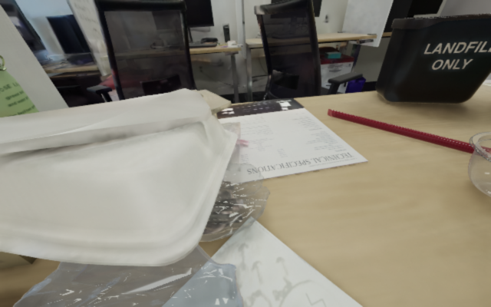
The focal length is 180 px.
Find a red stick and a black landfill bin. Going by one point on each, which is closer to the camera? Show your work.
Red stick: pixel (417, 133), depth ≈ 30.2 cm
Black landfill bin: pixel (458, 54), depth ≈ 34.6 cm
Compare the depths: 30.2 < 34.6
Closer: red stick
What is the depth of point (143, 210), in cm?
11.8
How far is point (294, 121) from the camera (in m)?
0.382
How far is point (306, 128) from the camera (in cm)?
35.6
